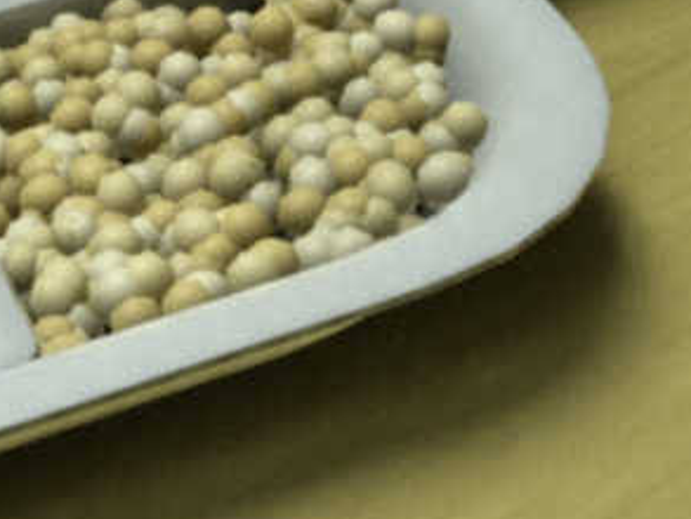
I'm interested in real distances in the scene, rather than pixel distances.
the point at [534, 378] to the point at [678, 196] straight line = 3.9 centimetres
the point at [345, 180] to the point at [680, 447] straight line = 5.0 centimetres
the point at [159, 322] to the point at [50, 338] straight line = 1.2 centimetres
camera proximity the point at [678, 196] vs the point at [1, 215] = The point at [1, 215]
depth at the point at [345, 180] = 21.6 centimetres
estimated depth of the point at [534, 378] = 21.6 centimetres
